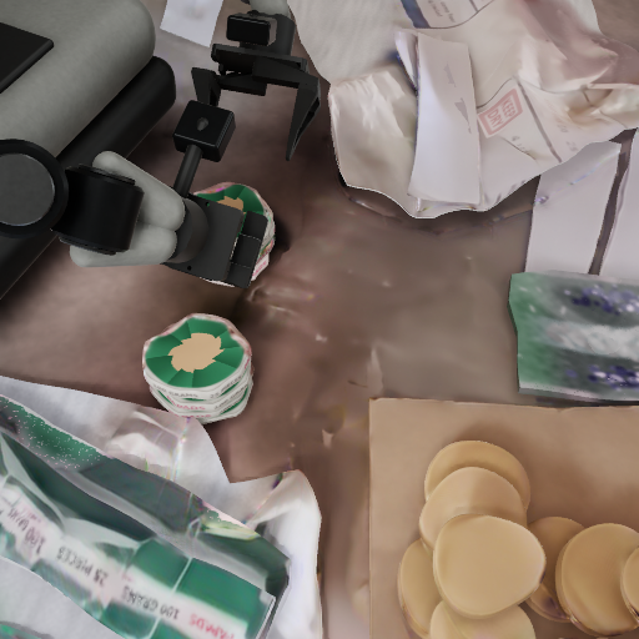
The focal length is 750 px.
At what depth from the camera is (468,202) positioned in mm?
856

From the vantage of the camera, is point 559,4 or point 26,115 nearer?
point 26,115

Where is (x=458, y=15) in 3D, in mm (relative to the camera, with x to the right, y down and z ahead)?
(211, -460, 1132)

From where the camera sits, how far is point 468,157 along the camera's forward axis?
0.91 metres

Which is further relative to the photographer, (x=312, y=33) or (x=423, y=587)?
(x=312, y=33)

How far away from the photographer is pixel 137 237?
1.859 feet

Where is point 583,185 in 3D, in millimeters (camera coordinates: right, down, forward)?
(332, -169, 941)

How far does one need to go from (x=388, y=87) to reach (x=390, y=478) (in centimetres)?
52.5

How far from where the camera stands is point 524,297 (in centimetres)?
81.9

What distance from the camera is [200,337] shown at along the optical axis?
695 millimetres

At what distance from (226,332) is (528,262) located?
37.2 centimetres

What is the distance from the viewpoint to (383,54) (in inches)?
41.27

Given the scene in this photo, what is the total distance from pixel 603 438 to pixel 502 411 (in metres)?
0.10

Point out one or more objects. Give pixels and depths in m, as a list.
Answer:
- white strip (457, 167): 0.892 m

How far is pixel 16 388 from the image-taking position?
0.71m

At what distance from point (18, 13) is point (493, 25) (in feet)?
2.12

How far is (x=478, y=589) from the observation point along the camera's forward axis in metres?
0.59

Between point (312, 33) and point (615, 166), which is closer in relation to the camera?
point (615, 166)
